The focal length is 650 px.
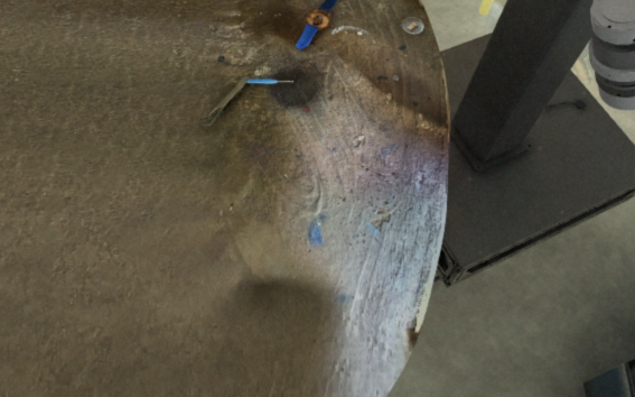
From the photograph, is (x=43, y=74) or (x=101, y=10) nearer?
(x=43, y=74)

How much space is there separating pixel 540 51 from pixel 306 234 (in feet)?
2.266

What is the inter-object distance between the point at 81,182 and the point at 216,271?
0.740ft

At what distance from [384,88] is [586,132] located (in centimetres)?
94.8

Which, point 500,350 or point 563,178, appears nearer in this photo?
point 563,178

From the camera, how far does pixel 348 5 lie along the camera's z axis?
1.066 meters

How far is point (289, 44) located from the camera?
1017 mm

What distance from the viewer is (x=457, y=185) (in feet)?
5.289

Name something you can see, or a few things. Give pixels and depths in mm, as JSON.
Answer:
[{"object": "green tweezers", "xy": [217, 111], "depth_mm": 939}, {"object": "watch", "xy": [327, 5], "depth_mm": 1057}]

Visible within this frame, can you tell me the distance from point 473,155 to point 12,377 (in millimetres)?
1198

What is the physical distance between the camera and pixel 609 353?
1898 mm

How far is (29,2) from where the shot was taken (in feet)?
3.321

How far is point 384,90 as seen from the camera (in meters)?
0.986

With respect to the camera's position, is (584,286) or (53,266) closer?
(53,266)

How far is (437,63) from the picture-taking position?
1020 mm

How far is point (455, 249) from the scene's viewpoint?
5.022ft

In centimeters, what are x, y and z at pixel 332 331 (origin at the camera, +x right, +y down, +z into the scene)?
(1.8, 16.3, 81.3)

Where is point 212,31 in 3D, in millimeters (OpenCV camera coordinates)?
(-166, -261, 1018)
